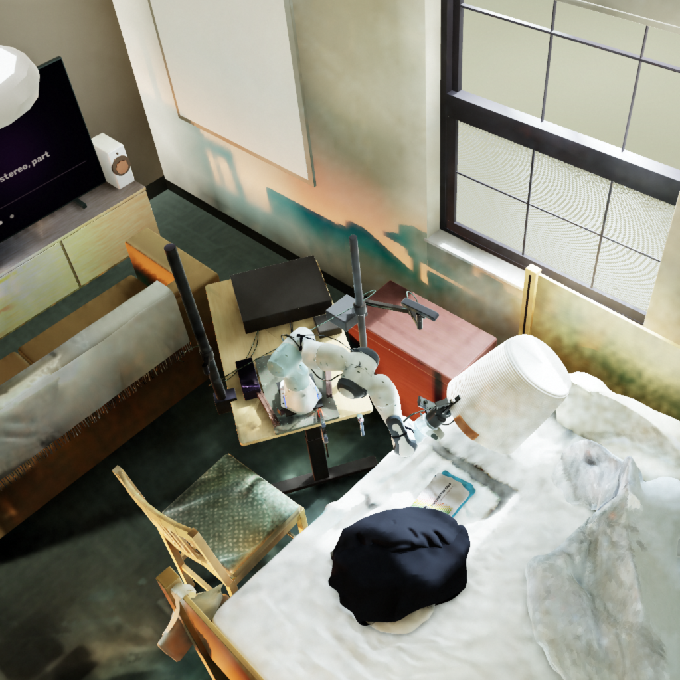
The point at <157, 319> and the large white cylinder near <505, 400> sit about 6.3 ft from each other.
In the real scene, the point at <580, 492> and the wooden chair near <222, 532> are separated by 4.9 ft, point to point.
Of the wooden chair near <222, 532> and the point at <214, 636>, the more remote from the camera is the wooden chair near <222, 532>.
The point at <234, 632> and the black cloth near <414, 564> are 2.4 ft apart.
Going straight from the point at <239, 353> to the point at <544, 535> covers 5.2 ft.
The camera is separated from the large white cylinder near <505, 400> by 10.4 ft.
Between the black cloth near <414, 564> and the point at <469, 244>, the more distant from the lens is the point at <469, 244>.
